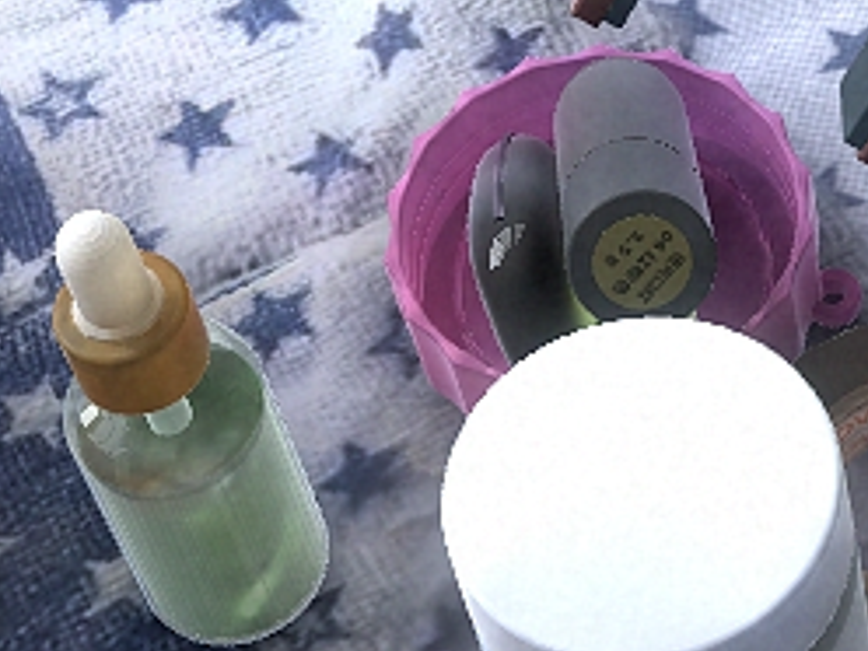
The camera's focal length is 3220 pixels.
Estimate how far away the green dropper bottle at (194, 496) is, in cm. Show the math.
Actual span ≈ 3.0 cm
Endpoints: (112, 533), (297, 450)
Span in pixels = √((297 - 112)² + (533 - 450)²) = 203 px
Distance from the camera = focal length · actual span / span in pixels = 3220 · 3.0 / 203 = 47.6 cm
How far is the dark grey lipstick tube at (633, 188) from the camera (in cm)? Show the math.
Actual span ≈ 2.1 cm
Endpoints: (560, 195), (702, 182)
Span in pixels = √((702 - 560)² + (195 - 182)²) = 143 px
Distance from the camera = focal length · actual span / span in pixels = 3220 · 2.1 / 143 = 47.3 cm
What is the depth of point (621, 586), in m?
0.381
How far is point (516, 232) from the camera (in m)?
0.477
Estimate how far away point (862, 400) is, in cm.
49.5
